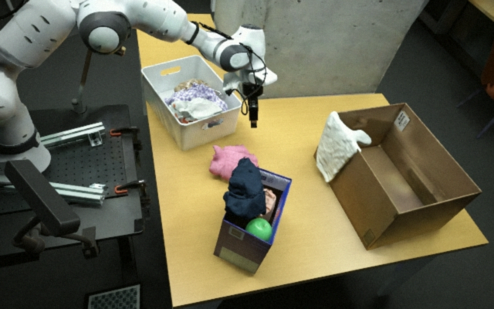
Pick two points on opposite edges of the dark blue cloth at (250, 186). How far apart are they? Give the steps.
Physical size ~ 10.8 cm
Endpoints: (227, 188), (263, 186)
Apparent size = sqrt((263 - 227)**2 + (188 - 186)**2) = 36 px
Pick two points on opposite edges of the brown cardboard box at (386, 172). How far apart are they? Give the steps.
Physical size ~ 46.0 cm
Endpoints: (343, 209), (432, 133)
Apparent size = sqrt((432 - 343)**2 + (209 - 133)**2) = 117 px
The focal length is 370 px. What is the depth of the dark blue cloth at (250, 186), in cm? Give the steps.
Depth = focal length * physical size / apparent size = 370 * 10.8 / 36 = 111.0 cm
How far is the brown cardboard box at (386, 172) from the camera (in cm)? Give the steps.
Depth = focal length * physical size / apparent size = 370 * 46.0 / 117 = 145.5 cm
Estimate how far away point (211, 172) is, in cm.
143.2
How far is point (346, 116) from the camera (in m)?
1.468
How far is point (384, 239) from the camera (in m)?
1.313
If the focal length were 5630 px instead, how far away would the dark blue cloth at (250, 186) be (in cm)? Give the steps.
Depth = focal length * physical size / apparent size = 5630 * 10.8 / 36 = 1689.0 cm
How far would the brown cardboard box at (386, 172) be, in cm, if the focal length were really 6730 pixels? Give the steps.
Depth = focal length * physical size / apparent size = 6730 * 46.0 / 117 = 2646.0 cm
